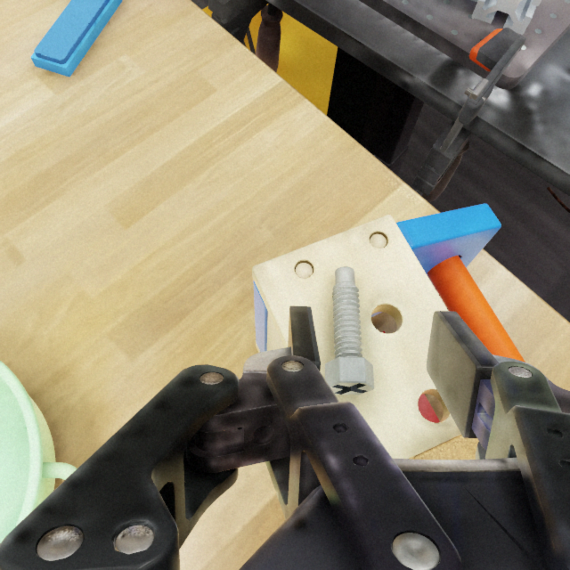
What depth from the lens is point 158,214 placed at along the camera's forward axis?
1.228 ft

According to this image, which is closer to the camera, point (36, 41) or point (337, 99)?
point (36, 41)

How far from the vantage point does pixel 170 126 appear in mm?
405

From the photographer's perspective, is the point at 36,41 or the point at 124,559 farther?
the point at 36,41

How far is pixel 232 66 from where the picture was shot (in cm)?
43.2

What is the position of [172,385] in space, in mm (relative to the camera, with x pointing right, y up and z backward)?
(-24, -21, -110)

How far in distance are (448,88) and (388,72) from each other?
0.174 feet

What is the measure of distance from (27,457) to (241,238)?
0.192m

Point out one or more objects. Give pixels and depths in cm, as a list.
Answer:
- small grey bolt [345, 298]: 21.2 cm
- blue block [79, 23]: 42.5 cm

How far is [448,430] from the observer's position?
20.4cm

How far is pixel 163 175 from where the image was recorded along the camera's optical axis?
1.271ft

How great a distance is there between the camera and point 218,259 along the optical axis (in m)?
0.362

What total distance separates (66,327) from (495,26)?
41.3cm

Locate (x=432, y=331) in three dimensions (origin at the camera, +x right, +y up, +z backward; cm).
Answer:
(4.7, -1.5, -16.5)

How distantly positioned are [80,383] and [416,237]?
0.223 metres

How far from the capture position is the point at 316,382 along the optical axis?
113mm

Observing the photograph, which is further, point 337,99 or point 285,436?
point 337,99

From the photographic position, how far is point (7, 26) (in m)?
0.440
